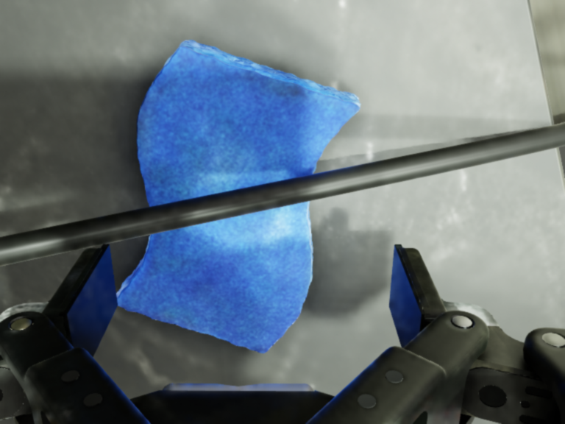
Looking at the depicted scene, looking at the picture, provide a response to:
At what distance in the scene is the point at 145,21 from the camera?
0.213 meters

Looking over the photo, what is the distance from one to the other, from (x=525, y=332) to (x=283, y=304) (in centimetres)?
11.5

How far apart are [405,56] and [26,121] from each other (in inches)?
5.95

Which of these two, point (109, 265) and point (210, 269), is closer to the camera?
point (109, 265)

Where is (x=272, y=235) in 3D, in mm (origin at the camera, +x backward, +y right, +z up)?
(-221, -4, -9)

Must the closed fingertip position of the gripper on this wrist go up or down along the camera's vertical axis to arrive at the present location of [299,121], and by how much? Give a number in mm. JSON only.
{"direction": "up", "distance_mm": 46}

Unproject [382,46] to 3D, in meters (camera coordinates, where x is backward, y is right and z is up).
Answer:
(-0.214, 0.037, 0.062)

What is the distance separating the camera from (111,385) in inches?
4.12

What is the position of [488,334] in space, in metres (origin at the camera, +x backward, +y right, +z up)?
(-0.127, 0.046, -0.027)

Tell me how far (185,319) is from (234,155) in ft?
0.241

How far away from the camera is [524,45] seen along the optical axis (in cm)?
21.3

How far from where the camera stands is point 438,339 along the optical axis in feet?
0.404

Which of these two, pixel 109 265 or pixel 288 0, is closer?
pixel 109 265

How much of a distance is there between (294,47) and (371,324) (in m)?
0.126

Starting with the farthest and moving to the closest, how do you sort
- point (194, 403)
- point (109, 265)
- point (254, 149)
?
1. point (254, 149)
2. point (109, 265)
3. point (194, 403)

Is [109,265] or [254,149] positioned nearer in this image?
[109,265]

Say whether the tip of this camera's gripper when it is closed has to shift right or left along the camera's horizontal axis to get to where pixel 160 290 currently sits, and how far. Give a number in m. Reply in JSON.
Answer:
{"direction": "left", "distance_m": 0.040}

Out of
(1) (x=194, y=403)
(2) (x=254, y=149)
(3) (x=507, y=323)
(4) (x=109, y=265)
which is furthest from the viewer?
(3) (x=507, y=323)

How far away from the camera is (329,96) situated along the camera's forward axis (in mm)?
202

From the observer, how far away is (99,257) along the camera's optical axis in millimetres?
164

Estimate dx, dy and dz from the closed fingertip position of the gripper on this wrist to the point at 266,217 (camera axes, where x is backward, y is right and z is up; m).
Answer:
(-0.031, 0.003, 0.012)

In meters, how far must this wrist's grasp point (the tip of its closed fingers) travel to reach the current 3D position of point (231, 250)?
0.036

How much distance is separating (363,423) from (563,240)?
18.2 cm

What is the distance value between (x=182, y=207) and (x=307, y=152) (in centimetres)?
5.3

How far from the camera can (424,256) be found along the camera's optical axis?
9.69 inches

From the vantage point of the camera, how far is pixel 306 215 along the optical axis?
8.67 inches

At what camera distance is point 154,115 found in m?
0.205
